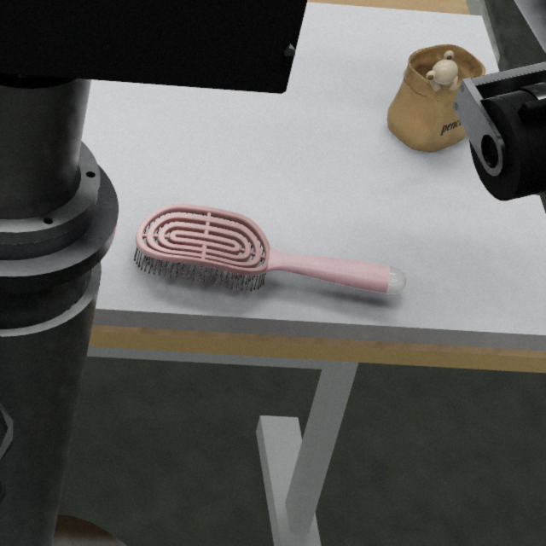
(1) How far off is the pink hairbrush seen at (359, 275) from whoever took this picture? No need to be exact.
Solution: about 190 cm
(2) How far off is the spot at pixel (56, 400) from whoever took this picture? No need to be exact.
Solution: about 155 cm
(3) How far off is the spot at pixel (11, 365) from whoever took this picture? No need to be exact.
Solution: about 149 cm
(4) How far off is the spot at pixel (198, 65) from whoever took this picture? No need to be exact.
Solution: about 134 cm
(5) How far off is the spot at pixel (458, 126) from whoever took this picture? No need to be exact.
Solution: about 211 cm
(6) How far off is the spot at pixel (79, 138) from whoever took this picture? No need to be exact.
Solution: about 145 cm
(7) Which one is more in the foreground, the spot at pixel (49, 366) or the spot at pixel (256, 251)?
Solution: the spot at pixel (49, 366)
